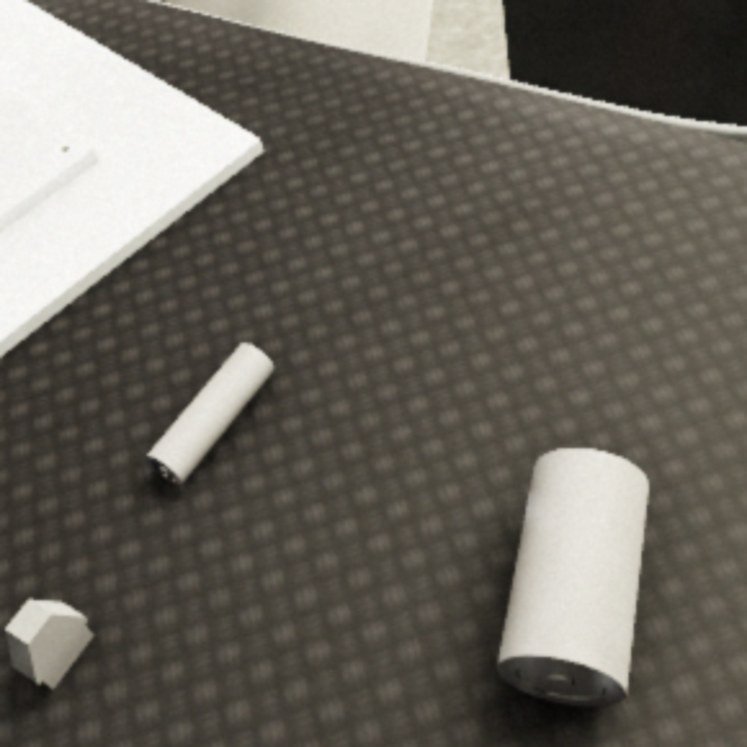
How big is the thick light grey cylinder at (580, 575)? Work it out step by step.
True size ≈ 6.6 cm
Endpoints: (557, 702), (603, 450)
Size in the image = sqrt((603 - 557)^2 + (702 - 450)^2) = 256 px
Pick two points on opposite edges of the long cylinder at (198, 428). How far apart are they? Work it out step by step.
True size ≈ 5.1 cm
Endpoints: (161, 473), (262, 351)
Size in the image = sqrt((262 - 161)^2 + (473 - 351)^2) = 158 px
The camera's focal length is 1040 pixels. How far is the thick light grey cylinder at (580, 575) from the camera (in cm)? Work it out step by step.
Depth = focal length * true size / size in the image = 1040 * 6.6 / 256 = 26.8 cm
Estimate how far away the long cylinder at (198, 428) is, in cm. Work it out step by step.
Depth = focal length * true size / size in the image = 1040 * 5.1 / 158 = 33.6 cm
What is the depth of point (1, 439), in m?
0.36
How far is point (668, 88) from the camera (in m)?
0.55
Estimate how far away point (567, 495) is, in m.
0.28
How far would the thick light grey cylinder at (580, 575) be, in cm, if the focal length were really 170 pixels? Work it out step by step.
Depth = focal length * true size / size in the image = 170 * 6.6 / 256 = 4.4 cm
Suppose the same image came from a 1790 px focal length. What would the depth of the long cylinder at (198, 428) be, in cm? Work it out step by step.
Depth = focal length * true size / size in the image = 1790 * 5.1 / 158 = 57.8 cm
